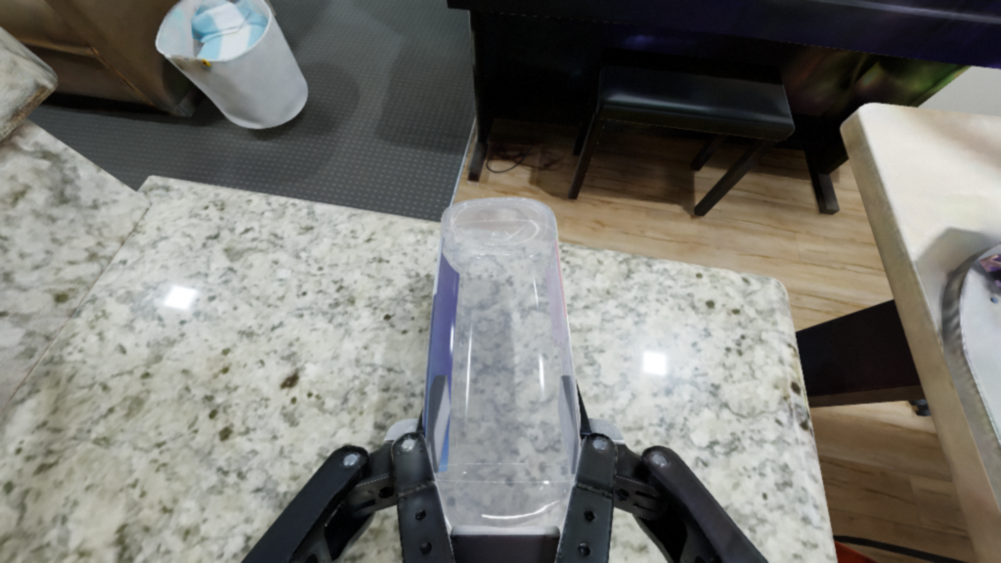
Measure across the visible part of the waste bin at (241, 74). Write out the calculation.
Actual span: about 37.6 cm
Edge pixels: (203, 92), (275, 18)
Apparent span = sqrt((275 - 203)^2 + (92 - 18)^2) = 103 px
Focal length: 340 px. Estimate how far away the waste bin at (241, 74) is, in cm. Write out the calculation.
Distance from the camera = focal length * actual span / apparent span = 340 * 37.6 / 103 = 124.1 cm
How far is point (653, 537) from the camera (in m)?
0.112
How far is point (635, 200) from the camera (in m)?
1.329
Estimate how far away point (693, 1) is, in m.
0.812
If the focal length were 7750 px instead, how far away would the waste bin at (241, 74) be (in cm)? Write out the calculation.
Distance from the camera = focal length * actual span / apparent span = 7750 * 37.6 / 103 = 2829.1 cm
